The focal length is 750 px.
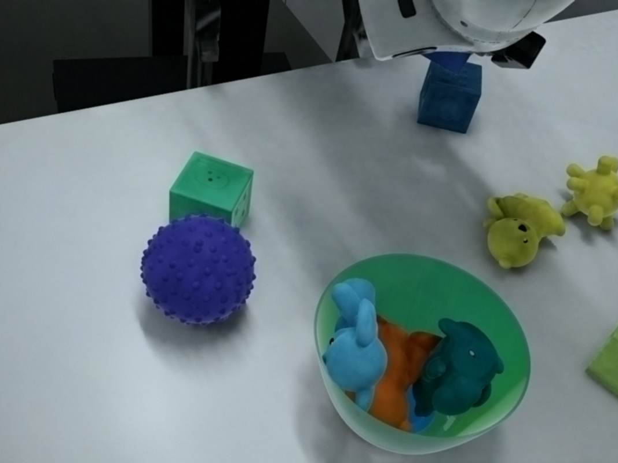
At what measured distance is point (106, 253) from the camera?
0.625 meters

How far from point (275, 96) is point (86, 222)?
0.257 metres

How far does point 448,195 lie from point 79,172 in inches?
13.71

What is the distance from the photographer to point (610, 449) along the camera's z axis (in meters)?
0.570

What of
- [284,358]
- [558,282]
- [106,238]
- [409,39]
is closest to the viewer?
[409,39]

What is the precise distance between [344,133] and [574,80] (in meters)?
0.326

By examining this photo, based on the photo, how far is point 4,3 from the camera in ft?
6.836

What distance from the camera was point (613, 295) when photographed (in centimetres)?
67.8

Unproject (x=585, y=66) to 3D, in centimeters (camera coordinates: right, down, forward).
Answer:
(34.6, -20.6, 93.1)

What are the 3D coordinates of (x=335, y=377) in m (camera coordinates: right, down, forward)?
(0.016, 0.092, 0.473)

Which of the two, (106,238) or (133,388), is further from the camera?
(106,238)

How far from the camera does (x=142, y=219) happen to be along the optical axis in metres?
0.655

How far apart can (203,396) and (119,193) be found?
217 millimetres

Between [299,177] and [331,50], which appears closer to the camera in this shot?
[299,177]

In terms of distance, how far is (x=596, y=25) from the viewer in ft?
3.293

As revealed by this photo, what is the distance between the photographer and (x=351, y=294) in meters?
0.497

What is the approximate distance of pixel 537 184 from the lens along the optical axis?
0.766 meters
